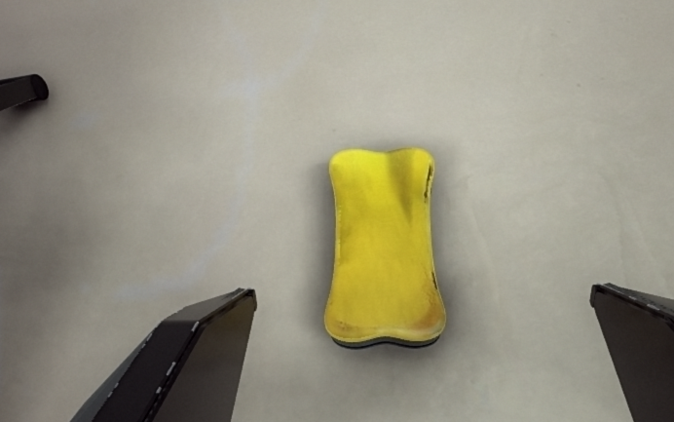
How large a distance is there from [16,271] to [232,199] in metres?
0.083

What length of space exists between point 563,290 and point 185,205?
0.144 m

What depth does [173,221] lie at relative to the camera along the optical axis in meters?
0.184

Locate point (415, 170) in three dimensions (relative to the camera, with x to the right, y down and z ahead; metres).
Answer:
(0.027, -0.014, 0.156)

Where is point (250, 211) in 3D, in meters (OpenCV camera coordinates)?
(-0.033, 0.000, 0.182)

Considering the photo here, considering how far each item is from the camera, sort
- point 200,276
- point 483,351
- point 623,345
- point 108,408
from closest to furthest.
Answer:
point 108,408 < point 623,345 < point 483,351 < point 200,276

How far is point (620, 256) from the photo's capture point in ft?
0.523

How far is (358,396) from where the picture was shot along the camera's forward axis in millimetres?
151

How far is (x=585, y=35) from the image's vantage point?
200mm

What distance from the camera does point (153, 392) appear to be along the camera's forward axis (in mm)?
70

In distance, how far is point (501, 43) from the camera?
0.666 feet

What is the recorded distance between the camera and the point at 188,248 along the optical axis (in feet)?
0.586

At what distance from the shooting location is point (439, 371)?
15.1cm

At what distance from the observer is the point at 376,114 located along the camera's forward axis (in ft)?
0.637

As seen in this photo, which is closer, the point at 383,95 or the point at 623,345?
the point at 623,345

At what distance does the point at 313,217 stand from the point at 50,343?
0.100 metres

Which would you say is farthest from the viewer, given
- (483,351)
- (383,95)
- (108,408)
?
(383,95)

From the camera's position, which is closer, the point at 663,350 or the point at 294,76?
the point at 663,350

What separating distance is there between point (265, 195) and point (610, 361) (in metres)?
0.135

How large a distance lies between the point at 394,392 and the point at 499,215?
74mm

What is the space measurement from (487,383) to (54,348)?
0.485 ft

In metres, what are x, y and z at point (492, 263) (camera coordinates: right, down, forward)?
(0.056, 0.019, 0.163)

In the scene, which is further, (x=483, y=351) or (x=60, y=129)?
(x=60, y=129)
